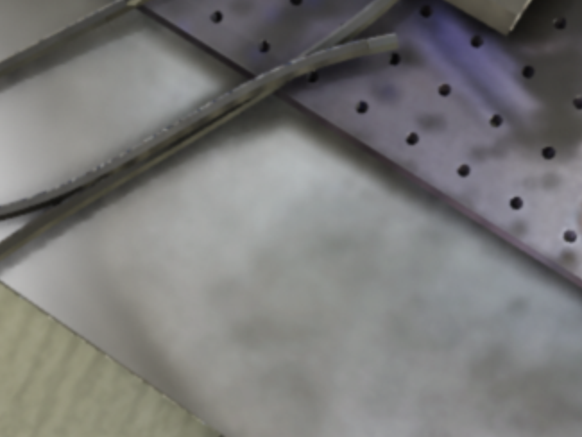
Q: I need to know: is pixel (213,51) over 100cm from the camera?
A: No
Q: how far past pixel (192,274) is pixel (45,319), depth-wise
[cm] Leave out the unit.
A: 74.2
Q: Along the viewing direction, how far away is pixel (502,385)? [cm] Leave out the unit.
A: 49.8
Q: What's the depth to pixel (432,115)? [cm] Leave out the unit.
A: 51.1
